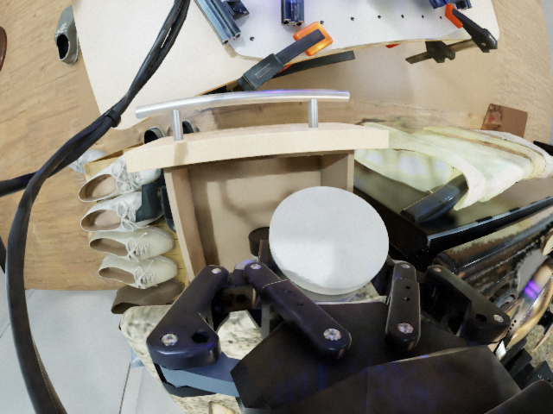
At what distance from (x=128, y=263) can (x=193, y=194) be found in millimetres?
399

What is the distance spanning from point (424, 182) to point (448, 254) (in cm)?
14.4

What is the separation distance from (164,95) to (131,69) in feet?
0.164

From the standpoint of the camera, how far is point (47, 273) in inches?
38.44

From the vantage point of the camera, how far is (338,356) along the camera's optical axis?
2.41 inches

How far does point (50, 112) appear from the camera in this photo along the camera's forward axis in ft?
2.366

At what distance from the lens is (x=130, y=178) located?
45.8 cm

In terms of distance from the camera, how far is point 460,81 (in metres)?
1.026

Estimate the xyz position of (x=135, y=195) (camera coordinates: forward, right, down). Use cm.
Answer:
(48.8, -31.5, -2.6)

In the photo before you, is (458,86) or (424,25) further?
(458,86)

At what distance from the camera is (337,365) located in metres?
0.060

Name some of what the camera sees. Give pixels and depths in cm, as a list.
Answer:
- yellow towel [429,166]: 26.8 cm
- drawer [231,180]: 30.0 cm

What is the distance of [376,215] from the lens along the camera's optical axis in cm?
13.9

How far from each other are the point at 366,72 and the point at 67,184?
4.808 feet

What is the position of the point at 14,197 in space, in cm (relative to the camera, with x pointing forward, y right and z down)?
(78.9, -141.7, -4.9)

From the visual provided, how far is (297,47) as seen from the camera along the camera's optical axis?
7.90 inches

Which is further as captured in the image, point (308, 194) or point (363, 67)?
point (363, 67)

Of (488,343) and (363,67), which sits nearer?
(488,343)
